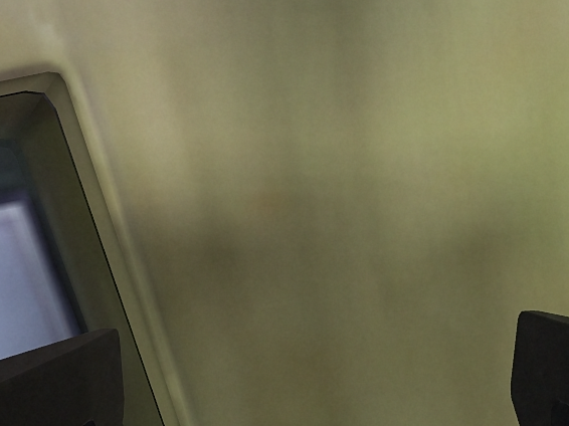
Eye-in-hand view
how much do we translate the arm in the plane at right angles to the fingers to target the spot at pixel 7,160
left: 5.2 centimetres; up: 2.4 centimetres
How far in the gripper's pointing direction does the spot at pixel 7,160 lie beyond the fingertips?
2.4 centimetres
